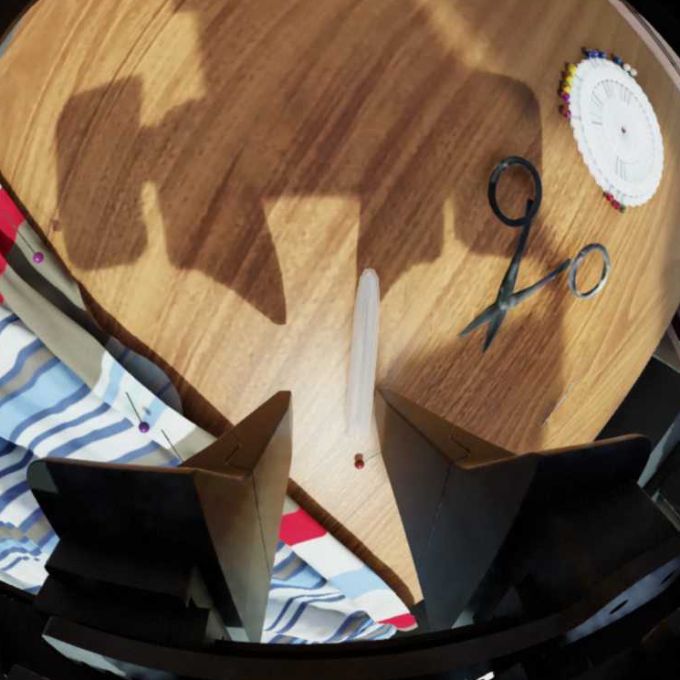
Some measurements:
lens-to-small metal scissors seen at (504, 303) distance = 13.5 cm
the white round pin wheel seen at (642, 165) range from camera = 11.6 cm
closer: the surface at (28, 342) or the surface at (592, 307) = the surface at (28, 342)
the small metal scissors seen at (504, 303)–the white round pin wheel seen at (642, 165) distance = 11.6 cm
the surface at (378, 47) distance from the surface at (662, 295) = 19.6 cm
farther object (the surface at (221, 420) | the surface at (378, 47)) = the surface at (221, 420)
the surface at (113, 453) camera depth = 14.2 cm
